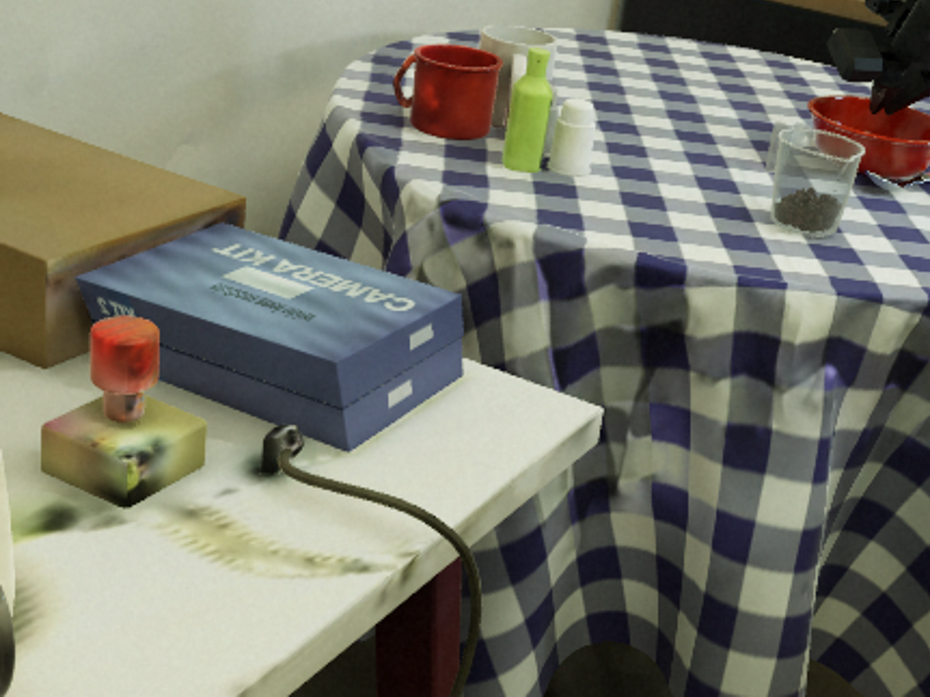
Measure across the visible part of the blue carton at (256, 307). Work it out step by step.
Physical size ≈ 21.9 cm
Endpoints: (110, 263), (424, 358)
Apparent size = √((424 - 110)² + (358 - 263)²) = 328 px
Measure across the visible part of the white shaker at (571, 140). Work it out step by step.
Physical size ≈ 7.7 cm
Endpoints: (568, 176), (576, 99)
Apparent size = √((576 - 568)² + (176 - 99)²) = 77 px
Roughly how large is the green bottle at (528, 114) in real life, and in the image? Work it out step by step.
Physical size ≈ 12.4 cm
Endpoints: (520, 172), (539, 47)
Apparent size = √((539 - 520)² + (172 - 47)²) = 126 px
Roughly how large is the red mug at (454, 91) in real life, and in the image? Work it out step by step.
Physical size ≈ 10.7 cm
Endpoints: (393, 81), (494, 99)
Apparent size = √((494 - 393)² + (99 - 81)²) = 103 px
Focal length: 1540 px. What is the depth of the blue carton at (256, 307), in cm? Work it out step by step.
Depth = focal length × physical size / apparent size = 1540 × 21.9 / 328 = 102.8 cm
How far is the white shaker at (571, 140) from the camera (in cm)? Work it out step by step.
Depth = focal length × physical size / apparent size = 1540 × 7.7 / 77 = 154.0 cm
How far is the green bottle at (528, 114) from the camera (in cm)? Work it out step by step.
Depth = focal length × physical size / apparent size = 1540 × 12.4 / 126 = 151.6 cm
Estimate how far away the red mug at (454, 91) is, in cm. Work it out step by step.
Depth = focal length × physical size / apparent size = 1540 × 10.7 / 103 = 160.0 cm
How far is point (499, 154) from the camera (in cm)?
157.3
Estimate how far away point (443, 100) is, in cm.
157.4
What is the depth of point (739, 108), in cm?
187.5
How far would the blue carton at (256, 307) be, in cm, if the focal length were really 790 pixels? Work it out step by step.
Depth = focal length × physical size / apparent size = 790 × 21.9 / 328 = 52.7 cm
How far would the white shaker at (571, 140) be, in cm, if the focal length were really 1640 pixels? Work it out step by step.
Depth = focal length × physical size / apparent size = 1640 × 7.7 / 77 = 164.0 cm
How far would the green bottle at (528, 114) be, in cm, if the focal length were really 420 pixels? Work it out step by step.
Depth = focal length × physical size / apparent size = 420 × 12.4 / 126 = 41.3 cm
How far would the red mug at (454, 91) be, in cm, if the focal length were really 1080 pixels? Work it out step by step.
Depth = focal length × physical size / apparent size = 1080 × 10.7 / 103 = 112.2 cm
